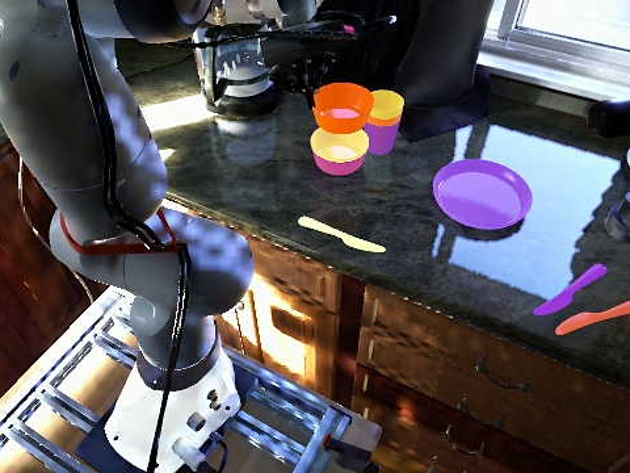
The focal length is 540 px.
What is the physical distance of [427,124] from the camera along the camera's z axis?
1.246 metres

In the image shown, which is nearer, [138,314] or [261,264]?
[138,314]

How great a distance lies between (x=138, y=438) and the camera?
77.4 cm

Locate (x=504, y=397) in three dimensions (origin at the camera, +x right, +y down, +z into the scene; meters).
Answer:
(0.363, 0.309, 1.069)

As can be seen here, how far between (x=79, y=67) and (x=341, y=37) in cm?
48.8

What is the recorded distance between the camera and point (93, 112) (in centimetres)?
39.5

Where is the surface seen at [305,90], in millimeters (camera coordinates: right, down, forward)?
(-18, -265, 987)

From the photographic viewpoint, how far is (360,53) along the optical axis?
1.291m

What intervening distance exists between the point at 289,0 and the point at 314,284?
56.1 cm

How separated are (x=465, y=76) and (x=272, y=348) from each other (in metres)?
0.813

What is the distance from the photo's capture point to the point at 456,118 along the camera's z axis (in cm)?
125.6

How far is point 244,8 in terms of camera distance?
75.0cm

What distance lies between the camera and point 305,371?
1.440m

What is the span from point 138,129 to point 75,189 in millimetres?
74

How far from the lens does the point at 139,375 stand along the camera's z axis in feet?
2.549

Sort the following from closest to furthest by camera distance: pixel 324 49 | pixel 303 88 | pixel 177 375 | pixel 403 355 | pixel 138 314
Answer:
pixel 138 314 → pixel 177 375 → pixel 324 49 → pixel 303 88 → pixel 403 355

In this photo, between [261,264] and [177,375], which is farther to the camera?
[261,264]
